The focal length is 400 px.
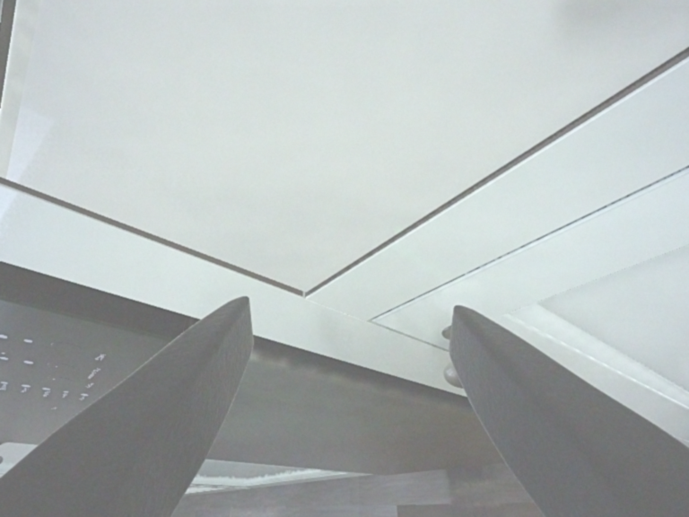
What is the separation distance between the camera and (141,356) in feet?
0.807

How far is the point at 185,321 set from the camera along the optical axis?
23.4 centimetres

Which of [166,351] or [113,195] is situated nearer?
[166,351]

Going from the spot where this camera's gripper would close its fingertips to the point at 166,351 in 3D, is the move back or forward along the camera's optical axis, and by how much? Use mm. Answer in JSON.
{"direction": "back", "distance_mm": 32}

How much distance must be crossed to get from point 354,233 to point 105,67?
92mm

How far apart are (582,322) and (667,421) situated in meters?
0.289

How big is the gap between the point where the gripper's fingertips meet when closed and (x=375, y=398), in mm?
237

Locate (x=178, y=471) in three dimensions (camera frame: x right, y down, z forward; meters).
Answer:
(-0.030, 0.038, 0.073)

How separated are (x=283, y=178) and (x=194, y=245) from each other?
0.055m

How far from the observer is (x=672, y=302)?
0.220 m

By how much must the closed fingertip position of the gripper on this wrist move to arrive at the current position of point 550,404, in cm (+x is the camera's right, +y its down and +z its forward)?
(3.2, 0.6, -4.6)

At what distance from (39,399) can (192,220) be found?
0.976ft

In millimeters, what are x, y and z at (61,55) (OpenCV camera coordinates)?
(-68, -49, 96)

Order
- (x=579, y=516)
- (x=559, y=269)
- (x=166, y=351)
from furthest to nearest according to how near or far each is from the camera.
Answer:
(x=559, y=269) > (x=166, y=351) > (x=579, y=516)

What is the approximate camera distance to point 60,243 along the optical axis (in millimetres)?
159

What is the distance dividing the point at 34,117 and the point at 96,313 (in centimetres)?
12.1

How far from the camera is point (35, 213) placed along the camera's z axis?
14.4 cm

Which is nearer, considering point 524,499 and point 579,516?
point 579,516

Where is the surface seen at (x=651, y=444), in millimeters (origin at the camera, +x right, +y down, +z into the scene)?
(46, 28, 60)

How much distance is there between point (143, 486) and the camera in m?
0.061

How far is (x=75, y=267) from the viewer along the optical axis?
0.174 metres

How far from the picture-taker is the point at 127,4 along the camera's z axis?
8.7cm

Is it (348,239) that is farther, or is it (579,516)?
(348,239)

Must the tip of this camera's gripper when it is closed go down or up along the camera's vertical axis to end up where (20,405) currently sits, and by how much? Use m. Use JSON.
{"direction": "down", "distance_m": 0.107}

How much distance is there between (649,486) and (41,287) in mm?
233

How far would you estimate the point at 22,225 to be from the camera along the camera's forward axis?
0.491 feet

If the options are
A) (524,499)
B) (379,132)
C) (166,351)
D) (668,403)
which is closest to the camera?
(166,351)
